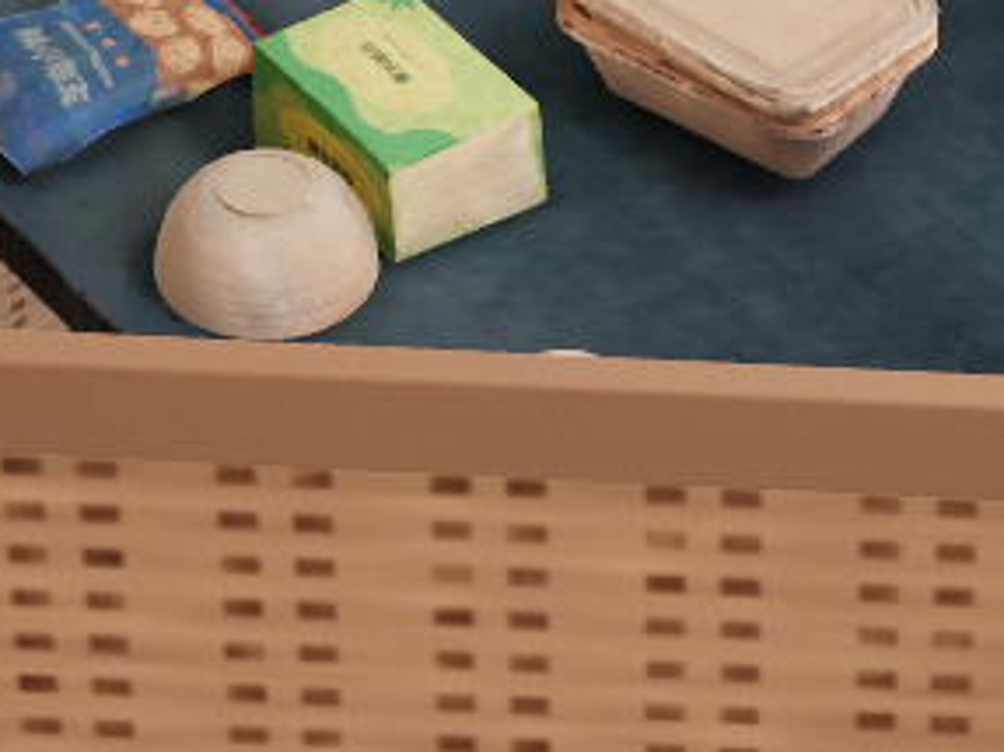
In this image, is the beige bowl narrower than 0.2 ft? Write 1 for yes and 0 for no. 0
